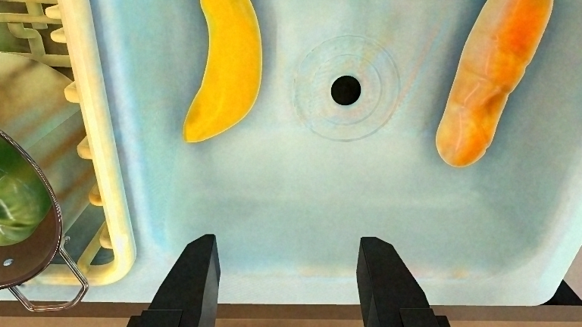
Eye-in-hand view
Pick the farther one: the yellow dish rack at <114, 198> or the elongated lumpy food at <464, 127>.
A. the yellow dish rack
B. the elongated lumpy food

B

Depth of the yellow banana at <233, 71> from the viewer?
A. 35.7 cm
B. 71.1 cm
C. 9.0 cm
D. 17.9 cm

D

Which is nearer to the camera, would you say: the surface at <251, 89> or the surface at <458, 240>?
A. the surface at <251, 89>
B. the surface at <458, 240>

A

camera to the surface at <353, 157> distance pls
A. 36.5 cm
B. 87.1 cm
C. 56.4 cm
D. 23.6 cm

D

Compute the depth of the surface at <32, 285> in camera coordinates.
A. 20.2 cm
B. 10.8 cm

A

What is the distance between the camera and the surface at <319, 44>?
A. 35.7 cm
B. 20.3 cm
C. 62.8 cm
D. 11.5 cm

B

